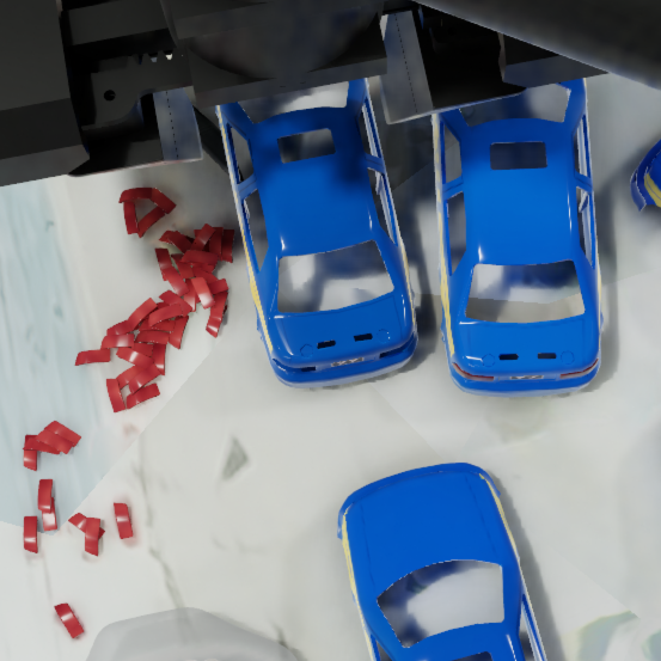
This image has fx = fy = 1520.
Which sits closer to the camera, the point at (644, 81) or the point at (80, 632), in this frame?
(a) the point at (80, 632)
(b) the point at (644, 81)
(b)
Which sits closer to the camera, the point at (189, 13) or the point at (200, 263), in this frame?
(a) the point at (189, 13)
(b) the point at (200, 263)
(a)
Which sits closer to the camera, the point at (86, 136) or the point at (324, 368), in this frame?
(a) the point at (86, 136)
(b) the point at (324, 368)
(a)
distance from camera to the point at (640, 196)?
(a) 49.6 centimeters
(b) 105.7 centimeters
(a)
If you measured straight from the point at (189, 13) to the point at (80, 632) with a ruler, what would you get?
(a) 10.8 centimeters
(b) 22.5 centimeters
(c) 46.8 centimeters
(b)
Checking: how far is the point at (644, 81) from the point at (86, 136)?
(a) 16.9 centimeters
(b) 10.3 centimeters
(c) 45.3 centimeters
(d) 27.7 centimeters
(a)
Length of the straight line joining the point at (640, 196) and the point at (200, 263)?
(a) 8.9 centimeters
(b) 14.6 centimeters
(b)
